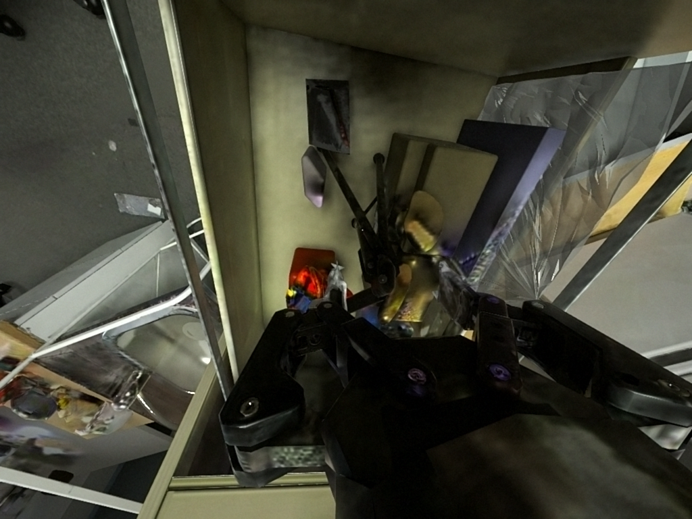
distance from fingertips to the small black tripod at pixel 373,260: 1.9 centimeters
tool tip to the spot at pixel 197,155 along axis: 4.4 centimeters
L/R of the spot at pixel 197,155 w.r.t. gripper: Left
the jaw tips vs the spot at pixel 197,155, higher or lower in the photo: Lower
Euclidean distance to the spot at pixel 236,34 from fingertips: 28.8 centimeters
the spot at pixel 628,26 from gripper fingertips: 20.4 centimeters
